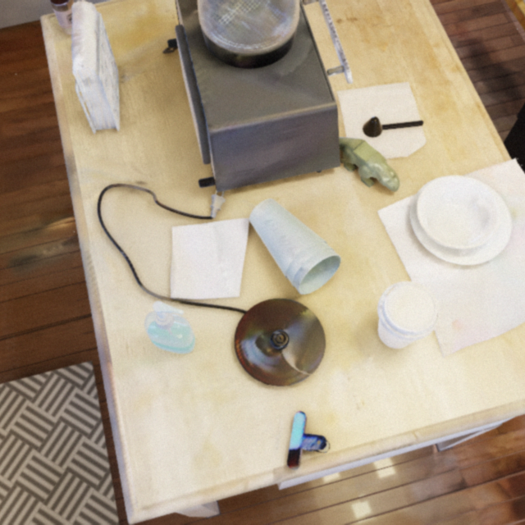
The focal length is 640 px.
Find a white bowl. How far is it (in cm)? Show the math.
Pixel: (440, 204)
Endpoints: (416, 212), (500, 212)
Span in pixels = 500 - 416 = 84 px
Physical span ≈ 13.8 cm
Distance from the camera = focal length · physical span / span in pixels = 640 · 13.8 / 84 = 105.1 cm
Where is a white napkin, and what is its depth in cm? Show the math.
Pixel: (198, 256)
Endpoints: (172, 258), (244, 258)
Span in pixels = 244 - 172 = 72 px
Physical span ≈ 12.4 cm
Distance from the camera = focal length · physical span / span in pixels = 640 · 12.4 / 72 = 110.2 cm
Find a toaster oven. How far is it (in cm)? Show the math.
Pixel: (288, 95)
Endpoints: (188, 97), (349, 65)
Span in pixels = √((349 - 188)² + (97 - 65)²) = 164 px
Physical span ≈ 26.1 cm
Distance from the camera = focal length · physical span / span in pixels = 640 · 26.1 / 164 = 101.9 cm
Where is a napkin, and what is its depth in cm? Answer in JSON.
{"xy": [402, 98], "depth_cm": 122.7}
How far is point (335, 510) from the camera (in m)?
1.774
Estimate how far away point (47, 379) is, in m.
1.943
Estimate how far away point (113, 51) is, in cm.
129.9
